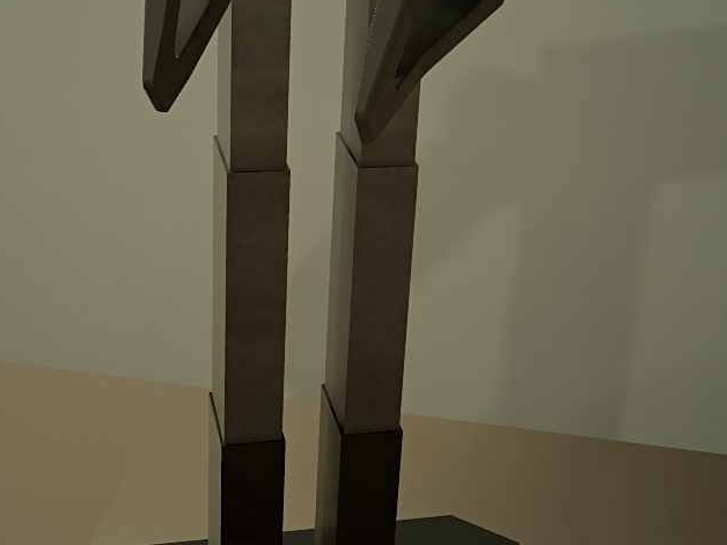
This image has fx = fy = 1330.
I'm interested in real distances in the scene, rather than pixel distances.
How much is the distance from the point at (351, 517) to the point at (350, 473)? Use a full sentence.
The point at (350, 473) lies at a distance from the point at (351, 517) of about 4.3 cm.

Estimate how far from the lens the point at (224, 380) is. Use a full sentence.
Relative to the camera, the point at (224, 380) sits at a depth of 100.8 cm.

Give me the depth of the point at (286, 102). Use a full sentence.
In this image, the depth of the point at (286, 102) is roughly 91.9 cm.

Taking the point at (167, 9) as the reference, how far behind it is the point at (251, 133) in depth? Use a full sentence.
The extra depth of the point at (251, 133) over the point at (167, 9) is 57.6 cm.

Can you estimate how far the point at (251, 133) is from the point at (286, 102)? Use a full sentence.
The distance separating the point at (286, 102) and the point at (251, 133) is roughly 3.3 cm.

